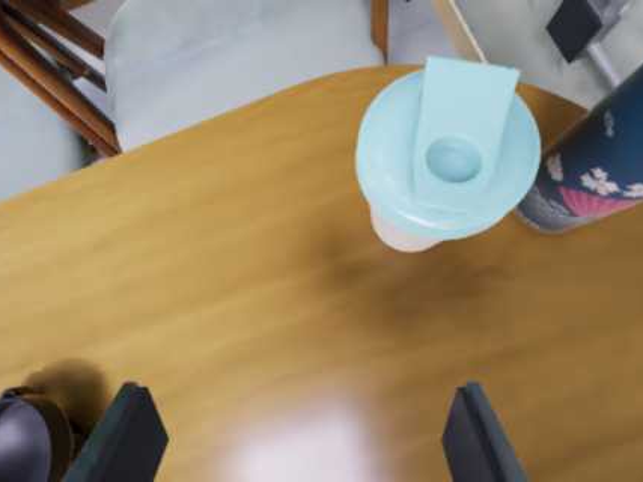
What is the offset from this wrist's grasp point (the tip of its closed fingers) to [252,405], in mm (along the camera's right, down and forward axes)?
(-53, 87, 187)

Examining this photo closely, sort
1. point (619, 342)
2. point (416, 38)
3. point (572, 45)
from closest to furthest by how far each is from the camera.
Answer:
point (619, 342)
point (572, 45)
point (416, 38)

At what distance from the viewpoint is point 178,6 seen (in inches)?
23.25

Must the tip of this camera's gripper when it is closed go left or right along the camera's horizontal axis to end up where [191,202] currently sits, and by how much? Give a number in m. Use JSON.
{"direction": "left", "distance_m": 0.121}

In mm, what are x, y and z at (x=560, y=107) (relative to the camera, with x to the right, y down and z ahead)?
(222, -123, 320)

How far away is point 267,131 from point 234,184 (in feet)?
0.206

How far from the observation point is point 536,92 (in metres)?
0.325

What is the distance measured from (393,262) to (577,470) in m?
0.207

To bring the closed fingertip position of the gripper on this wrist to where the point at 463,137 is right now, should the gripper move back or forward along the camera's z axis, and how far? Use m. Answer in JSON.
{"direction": "forward", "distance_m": 0.040}

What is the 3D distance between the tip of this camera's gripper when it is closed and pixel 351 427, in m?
0.204

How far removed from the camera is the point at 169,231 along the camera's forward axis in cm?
33.6

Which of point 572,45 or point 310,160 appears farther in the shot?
point 572,45

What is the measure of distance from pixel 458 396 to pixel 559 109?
330mm

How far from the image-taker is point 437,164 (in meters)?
0.151

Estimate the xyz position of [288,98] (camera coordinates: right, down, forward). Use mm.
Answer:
(-33, -144, 351)

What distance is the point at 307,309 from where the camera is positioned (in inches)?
12.09

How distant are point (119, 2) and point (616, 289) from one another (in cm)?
153.7

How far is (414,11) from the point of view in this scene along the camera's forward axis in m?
1.046

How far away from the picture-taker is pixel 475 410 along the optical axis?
0.095m

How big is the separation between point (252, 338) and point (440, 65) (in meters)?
0.251

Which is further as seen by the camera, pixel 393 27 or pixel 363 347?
pixel 393 27

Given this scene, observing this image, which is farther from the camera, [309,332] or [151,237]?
[151,237]

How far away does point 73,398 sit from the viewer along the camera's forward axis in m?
0.313

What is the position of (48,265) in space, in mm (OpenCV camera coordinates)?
(-268, 25, 342)

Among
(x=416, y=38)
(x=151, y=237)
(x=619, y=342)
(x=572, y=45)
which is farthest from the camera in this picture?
(x=416, y=38)

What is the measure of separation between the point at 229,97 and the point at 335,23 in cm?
20.5

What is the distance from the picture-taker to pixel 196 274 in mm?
324
